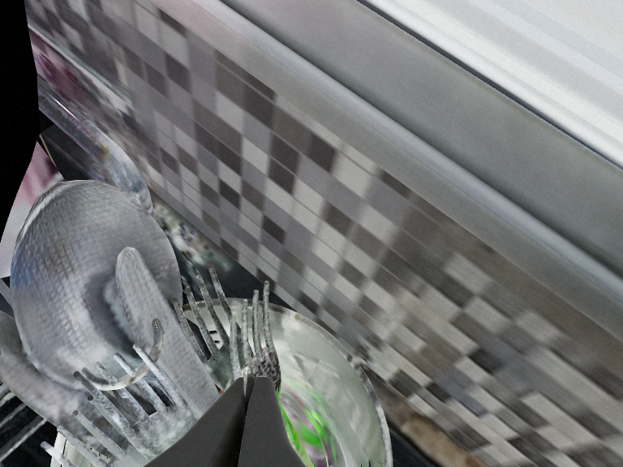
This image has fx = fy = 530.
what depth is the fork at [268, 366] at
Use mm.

213 millimetres

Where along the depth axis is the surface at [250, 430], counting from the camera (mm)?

91 millimetres

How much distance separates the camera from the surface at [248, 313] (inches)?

8.3 inches

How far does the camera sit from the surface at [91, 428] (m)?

0.166 metres

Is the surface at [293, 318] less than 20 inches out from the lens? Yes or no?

Yes

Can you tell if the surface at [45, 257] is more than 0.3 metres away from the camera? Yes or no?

No

